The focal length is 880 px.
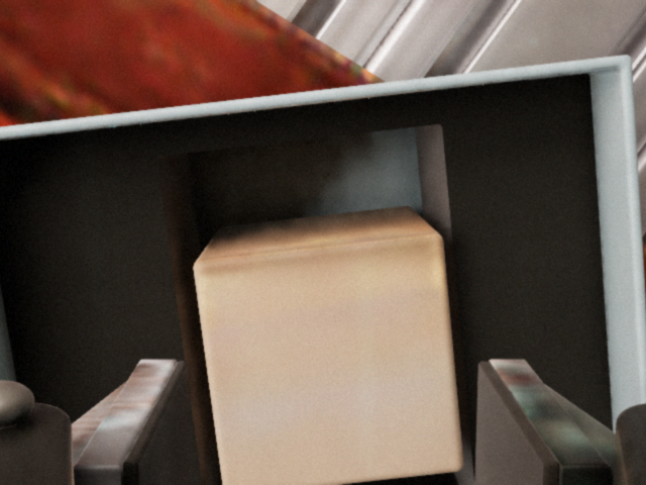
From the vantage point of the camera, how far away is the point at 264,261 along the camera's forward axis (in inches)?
7.72

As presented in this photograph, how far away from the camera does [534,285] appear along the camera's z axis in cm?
20.6

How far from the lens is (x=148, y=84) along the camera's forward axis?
0.25 meters

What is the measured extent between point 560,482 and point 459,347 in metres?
0.13

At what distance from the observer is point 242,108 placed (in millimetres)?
179

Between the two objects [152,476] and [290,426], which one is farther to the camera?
[290,426]

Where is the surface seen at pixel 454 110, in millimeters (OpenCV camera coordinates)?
(30, -30, 199)

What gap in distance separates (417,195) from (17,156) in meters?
0.11

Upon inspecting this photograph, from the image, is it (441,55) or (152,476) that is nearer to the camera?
(152,476)

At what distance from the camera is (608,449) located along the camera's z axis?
94 millimetres

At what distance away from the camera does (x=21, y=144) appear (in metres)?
0.20

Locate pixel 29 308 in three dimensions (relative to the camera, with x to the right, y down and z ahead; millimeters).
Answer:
(-68, 15, 204)

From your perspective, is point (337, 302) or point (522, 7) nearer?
point (337, 302)

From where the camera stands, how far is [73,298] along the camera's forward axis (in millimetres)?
204

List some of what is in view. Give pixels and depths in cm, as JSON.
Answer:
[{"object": "light brown block", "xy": [347, 337], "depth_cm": 19.9}]

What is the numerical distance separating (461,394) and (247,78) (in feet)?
0.35

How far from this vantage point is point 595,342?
0.21m

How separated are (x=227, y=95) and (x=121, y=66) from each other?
0.03m
